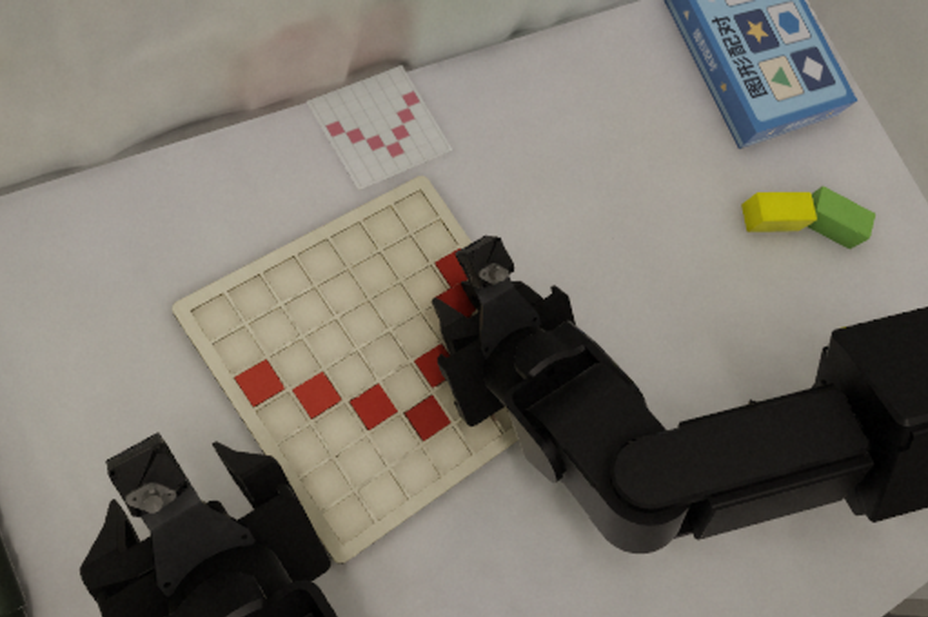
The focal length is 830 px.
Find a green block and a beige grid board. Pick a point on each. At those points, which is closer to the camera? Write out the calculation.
Green block: at (847, 216), depth ≈ 77.3 cm
Beige grid board: at (335, 285), depth ≈ 64.0 cm
Depths: 64.0 < 77.3
Closer: beige grid board
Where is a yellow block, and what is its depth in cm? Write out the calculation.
Location: (758, 211)
Edge pixels: (742, 212), (814, 212)
Size in the image = 814 − 742 = 72 px
Actual size ≈ 6.6 cm
Depth = focal length × actual size ÷ size in the image = 830 × 6.6 ÷ 72 = 76.1 cm
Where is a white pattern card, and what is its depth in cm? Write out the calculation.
Location: (384, 142)
Edge pixels: (354, 83), (405, 170)
Size in the image = √((405 − 354)² + (170 − 83)²) = 101 px
Actual size ≈ 8.7 cm
Depth = focal length × actual size ÷ size in the image = 830 × 8.7 ÷ 101 = 71.5 cm
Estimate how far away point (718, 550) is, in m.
0.678
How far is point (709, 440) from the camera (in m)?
0.477
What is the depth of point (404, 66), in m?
0.730
